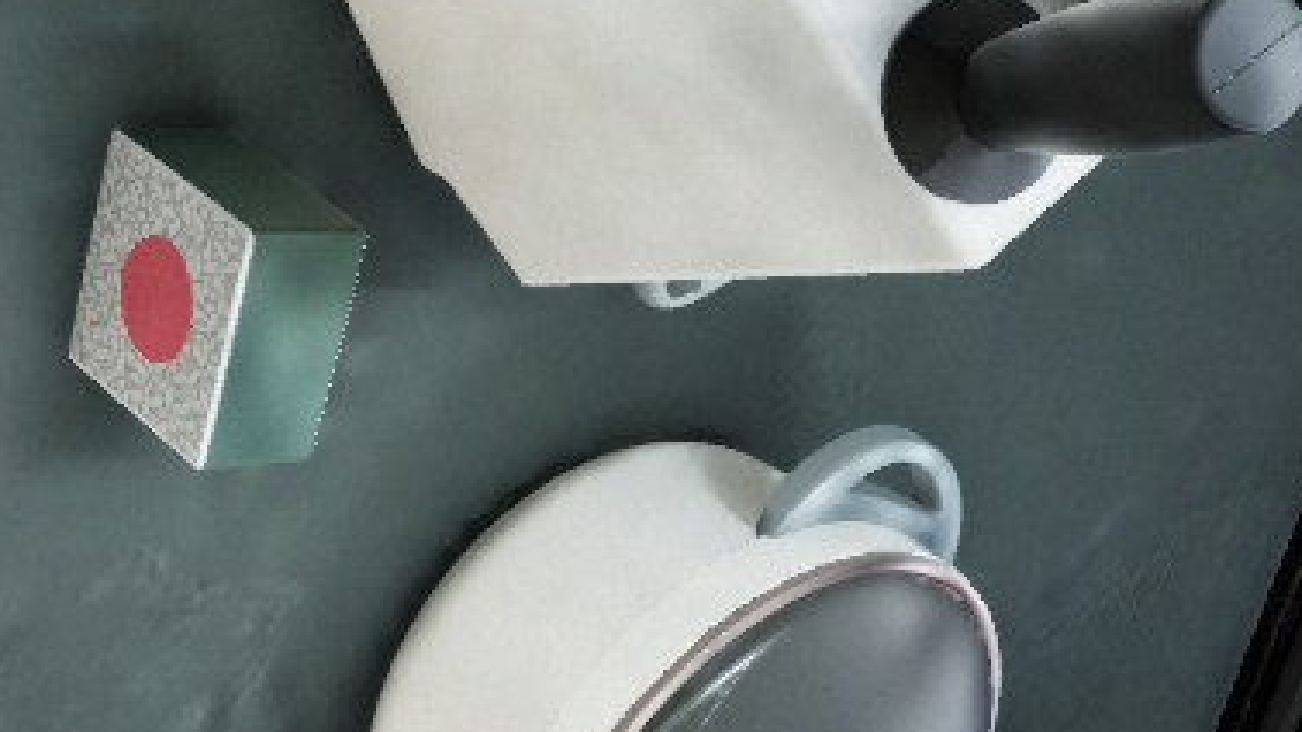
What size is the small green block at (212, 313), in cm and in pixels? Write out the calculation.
Real size ~ 4.8 cm
Edge pixels: (184, 458), (246, 145)
Size in pixels = sqrt((246 - 184)**2 + (458 - 145)**2) = 319 px
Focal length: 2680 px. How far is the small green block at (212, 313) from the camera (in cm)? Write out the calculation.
Distance from the camera = focal length * real size / size in pixels = 2680 * 4.8 / 319 = 40.3 cm
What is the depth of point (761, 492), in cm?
48.0
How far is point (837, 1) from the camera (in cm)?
29.5
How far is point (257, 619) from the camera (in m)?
0.464
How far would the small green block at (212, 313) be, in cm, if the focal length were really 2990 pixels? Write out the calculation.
Distance from the camera = focal length * real size / size in pixels = 2990 * 4.8 / 319 = 45.0 cm
